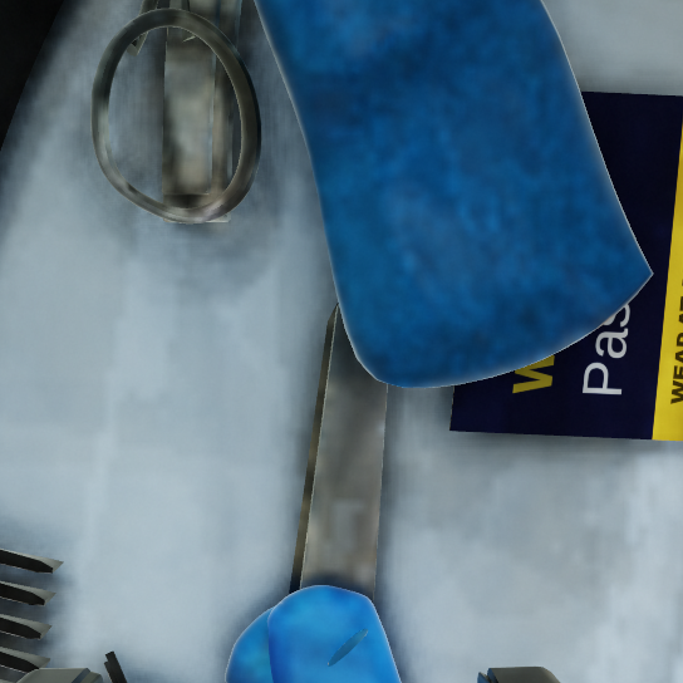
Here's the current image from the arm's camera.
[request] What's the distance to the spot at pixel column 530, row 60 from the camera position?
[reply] 15cm.
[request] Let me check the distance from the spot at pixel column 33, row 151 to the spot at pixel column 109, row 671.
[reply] 8cm.
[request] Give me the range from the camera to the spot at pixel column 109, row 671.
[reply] 19cm.
